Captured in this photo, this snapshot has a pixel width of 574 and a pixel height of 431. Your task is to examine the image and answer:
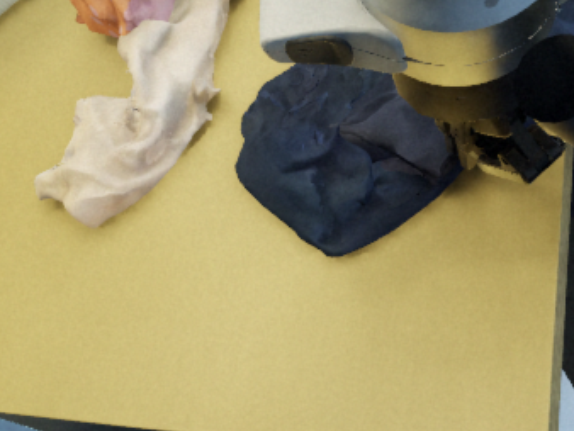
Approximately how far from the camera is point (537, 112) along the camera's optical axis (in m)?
0.124

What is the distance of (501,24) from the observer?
26.9cm

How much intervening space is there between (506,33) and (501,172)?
0.145 meters

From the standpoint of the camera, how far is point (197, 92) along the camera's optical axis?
65.8cm

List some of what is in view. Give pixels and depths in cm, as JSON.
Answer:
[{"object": "cream white clothing", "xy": [151, 134], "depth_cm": 66.4}]

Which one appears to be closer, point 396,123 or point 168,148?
point 396,123

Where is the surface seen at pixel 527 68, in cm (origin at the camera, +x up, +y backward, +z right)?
(2.6, -12.6, 4.2)

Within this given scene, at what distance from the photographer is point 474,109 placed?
0.348 m

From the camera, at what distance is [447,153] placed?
19.88 inches

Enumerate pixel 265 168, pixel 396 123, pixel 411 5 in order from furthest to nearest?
pixel 265 168
pixel 396 123
pixel 411 5

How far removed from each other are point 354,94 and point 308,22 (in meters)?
0.287

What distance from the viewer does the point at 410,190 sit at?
1.738ft

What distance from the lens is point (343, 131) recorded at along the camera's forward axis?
579 millimetres

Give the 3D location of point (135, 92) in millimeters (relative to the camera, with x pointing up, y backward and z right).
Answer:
(112, -682, -136)

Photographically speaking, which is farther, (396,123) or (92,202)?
(92,202)

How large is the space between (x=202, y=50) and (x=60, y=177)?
0.582 feet

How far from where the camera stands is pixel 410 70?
1.022 feet

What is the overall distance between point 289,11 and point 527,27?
100mm
